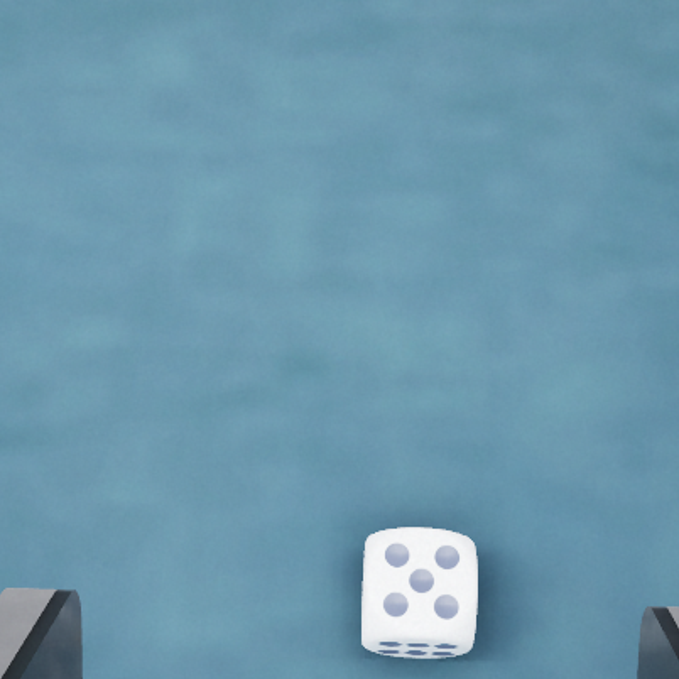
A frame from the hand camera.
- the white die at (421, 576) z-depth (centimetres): 23.0
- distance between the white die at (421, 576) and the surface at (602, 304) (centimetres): 6.6
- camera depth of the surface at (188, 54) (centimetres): 28.6
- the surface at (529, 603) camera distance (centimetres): 24.6
